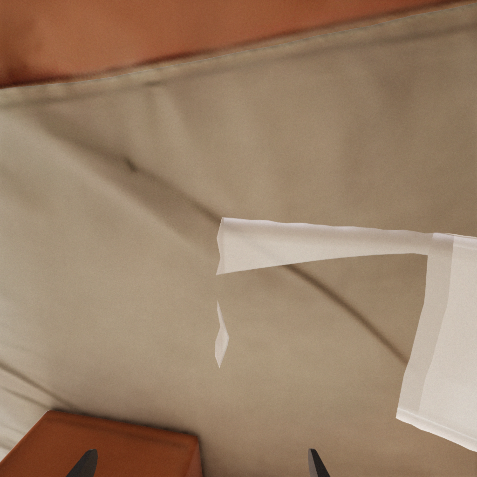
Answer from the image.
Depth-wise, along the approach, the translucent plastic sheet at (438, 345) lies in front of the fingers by 1.7 inches.
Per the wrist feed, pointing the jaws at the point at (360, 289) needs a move up.
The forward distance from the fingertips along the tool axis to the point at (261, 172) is 2.6 inches.
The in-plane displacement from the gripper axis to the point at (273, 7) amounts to 0.9 inches to the right and 5.3 inches up.
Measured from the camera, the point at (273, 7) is 4.4 inches away.
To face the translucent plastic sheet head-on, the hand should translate 3.9 inches to the right and 0.1 inches up.
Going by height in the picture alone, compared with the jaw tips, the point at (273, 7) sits higher.
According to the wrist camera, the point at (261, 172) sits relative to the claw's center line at 2.9 inches up.
